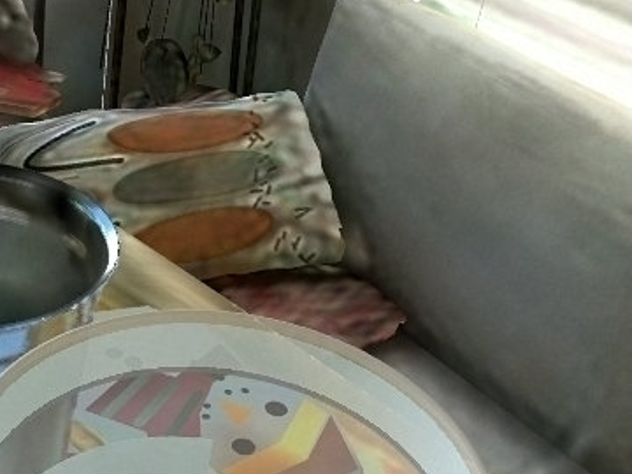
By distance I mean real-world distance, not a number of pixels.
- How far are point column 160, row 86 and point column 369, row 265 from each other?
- 1.9 feet
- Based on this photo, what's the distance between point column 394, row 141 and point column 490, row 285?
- 0.8 feet
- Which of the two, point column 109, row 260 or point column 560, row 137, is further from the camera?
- point column 560, row 137
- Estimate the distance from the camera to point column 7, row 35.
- 5.3 feet
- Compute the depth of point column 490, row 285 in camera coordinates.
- 4.4 feet
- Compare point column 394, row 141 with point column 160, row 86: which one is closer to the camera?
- point column 394, row 141
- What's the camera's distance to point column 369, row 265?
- 4.8 feet
